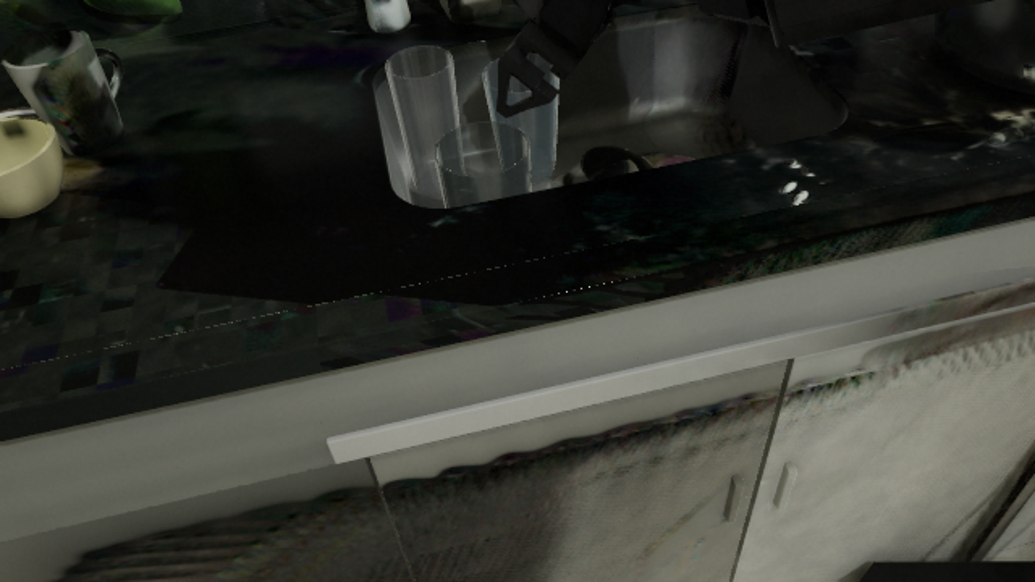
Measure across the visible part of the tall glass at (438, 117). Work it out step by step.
True size: about 6.7 cm
Endpoints: (401, 127), (459, 113)
Apparent size = sqrt((459 - 401)^2 + (127 - 113)^2) = 60 px
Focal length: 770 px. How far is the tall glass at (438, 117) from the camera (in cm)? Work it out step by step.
Depth = focal length * true size / apparent size = 770 * 6.7 / 60 = 86.0 cm
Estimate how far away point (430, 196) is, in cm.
92.7
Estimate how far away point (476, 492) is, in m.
0.797
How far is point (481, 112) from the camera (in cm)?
94.8
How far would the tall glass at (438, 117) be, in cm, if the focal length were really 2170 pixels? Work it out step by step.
Depth = focal length * true size / apparent size = 2170 * 6.7 / 60 = 242.3 cm
